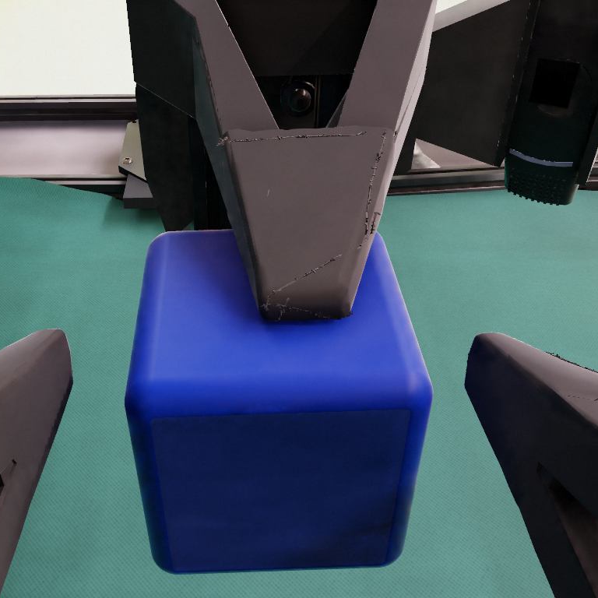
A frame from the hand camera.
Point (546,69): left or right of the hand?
Right

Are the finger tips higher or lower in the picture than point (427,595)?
Higher

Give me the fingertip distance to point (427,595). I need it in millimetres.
About 238 millimetres

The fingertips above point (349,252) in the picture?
No

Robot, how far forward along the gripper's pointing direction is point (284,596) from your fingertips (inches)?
About 3.3 inches

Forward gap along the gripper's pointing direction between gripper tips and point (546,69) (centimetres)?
About 15.5 centimetres

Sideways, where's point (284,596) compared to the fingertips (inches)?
0.5 inches right

